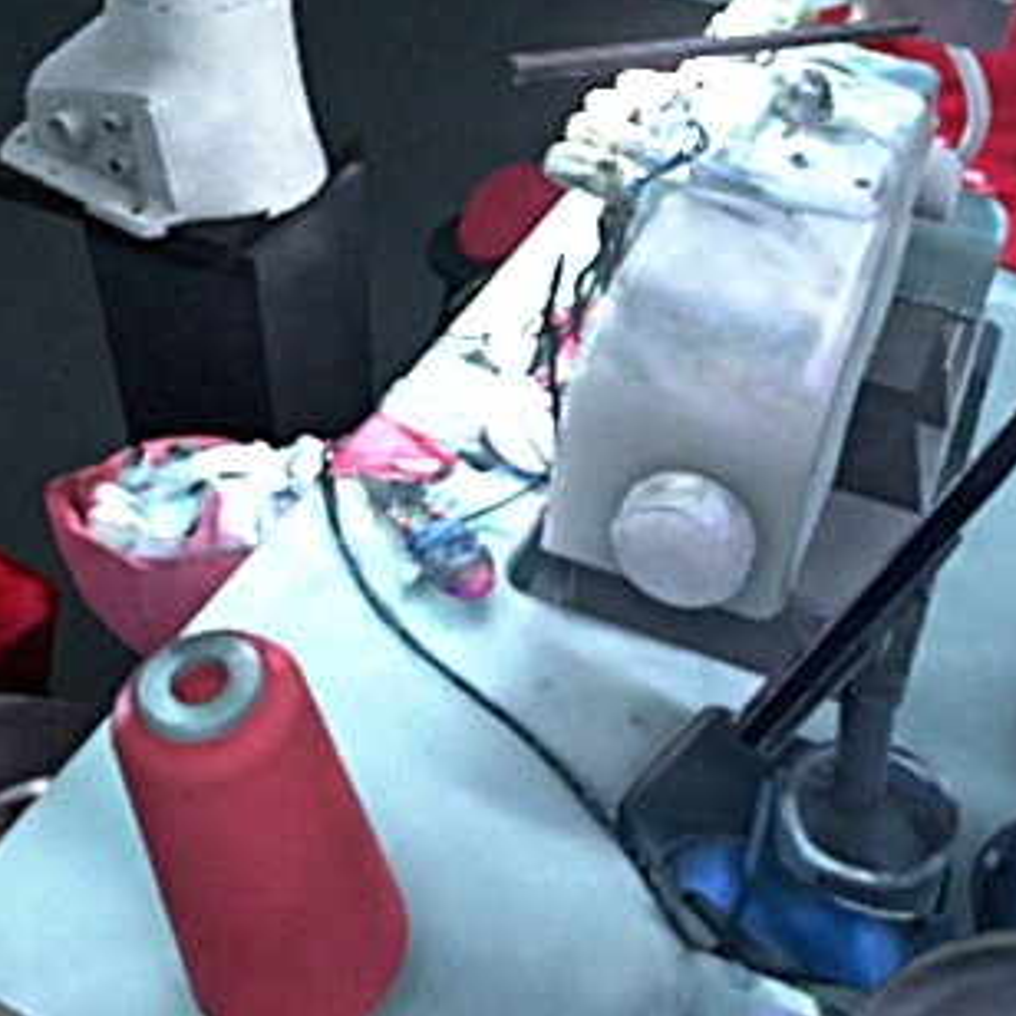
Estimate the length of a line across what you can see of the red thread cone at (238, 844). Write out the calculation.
Real size ≈ 6.7 cm
Opposite edges: (151, 874), (362, 803)
Size in the image = √((362 − 151)² + (874 − 803)²) = 223 px
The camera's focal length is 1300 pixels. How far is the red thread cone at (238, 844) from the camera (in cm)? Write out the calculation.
Distance = focal length × real size / size in the image = 1300 × 6.7 / 223 = 39.1 cm
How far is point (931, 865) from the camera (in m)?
0.47
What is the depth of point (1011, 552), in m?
0.68
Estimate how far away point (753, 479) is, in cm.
55.7
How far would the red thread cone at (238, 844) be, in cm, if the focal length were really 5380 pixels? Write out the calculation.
Distance = focal length × real size / size in the image = 5380 × 6.7 / 223 = 161.6 cm
